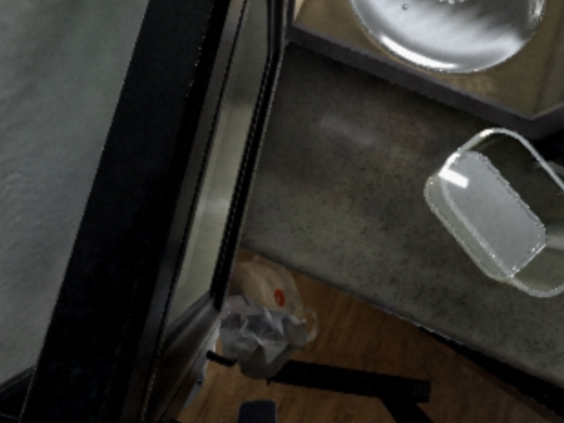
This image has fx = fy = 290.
[request] How far is the surface at (272, 327) from me, looking through this camera (centimetres)? Format: JSON
[reply] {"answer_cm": 91.8}
[request] Out of the clear container seen at (515, 192) and the surface at (170, 128), which is closer in? Format: JSON
[reply] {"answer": "surface at (170, 128)"}
[request] From this vantage point, how far off is the surface at (488, 363) (centimetres)? Format: JSON
[reply] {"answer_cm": 85.1}
[request] How far is the surface at (256, 219) from me, looking through this camera (centimetres)? Format: JSON
[reply] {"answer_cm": 37.6}
